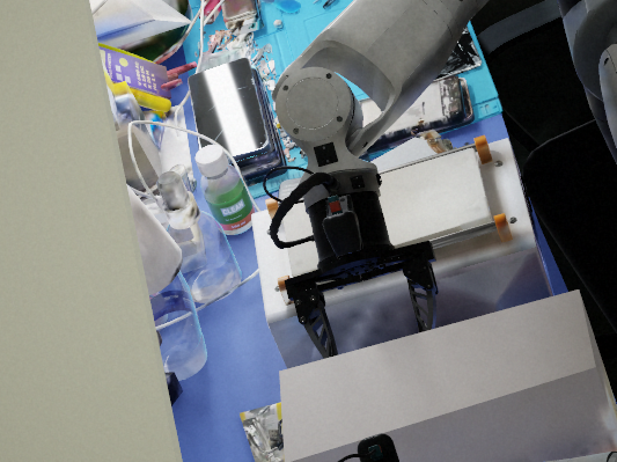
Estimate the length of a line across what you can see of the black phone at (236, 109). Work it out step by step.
True size: about 7.9 cm
Edge pixels: (194, 120), (260, 104)
Size in the image = sqrt((260 - 194)^2 + (120 - 104)^2) = 68 px
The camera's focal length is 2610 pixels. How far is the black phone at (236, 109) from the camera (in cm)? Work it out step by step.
Depth = focal length * true size / size in the image = 2610 * 7.9 / 68 = 303.2 cm
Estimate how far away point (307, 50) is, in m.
2.57
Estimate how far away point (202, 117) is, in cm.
303.3
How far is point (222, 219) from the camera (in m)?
2.90
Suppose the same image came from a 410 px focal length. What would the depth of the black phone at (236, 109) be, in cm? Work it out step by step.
Depth = focal length * true size / size in the image = 410 * 7.9 / 68 = 47.6 cm
